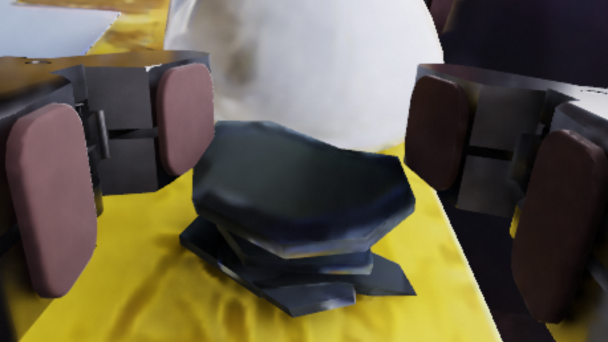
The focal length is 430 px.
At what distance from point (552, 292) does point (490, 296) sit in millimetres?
1089

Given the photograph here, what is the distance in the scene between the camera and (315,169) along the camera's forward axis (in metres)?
0.140

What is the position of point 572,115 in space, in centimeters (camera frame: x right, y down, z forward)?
(4.4, -0.9, 7.2)

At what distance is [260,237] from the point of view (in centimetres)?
11.9

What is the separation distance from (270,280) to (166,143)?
5.4cm

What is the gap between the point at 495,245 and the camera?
1007 mm

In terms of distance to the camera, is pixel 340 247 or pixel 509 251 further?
pixel 509 251

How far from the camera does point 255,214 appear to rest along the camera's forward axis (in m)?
0.122

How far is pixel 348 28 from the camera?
197mm

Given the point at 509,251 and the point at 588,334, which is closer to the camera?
the point at 588,334

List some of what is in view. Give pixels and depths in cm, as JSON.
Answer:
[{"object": "dark flat shard", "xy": [275, 207], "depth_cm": 12.5}]

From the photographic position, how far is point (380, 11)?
204 mm

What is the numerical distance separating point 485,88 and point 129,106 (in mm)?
87

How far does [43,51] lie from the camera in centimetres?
26.8

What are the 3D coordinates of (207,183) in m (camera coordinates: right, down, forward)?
(-0.028, 0.004, 0.126)

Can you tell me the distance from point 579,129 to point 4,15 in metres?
0.365

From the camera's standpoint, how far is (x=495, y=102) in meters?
0.105

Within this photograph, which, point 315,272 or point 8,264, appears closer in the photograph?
point 8,264
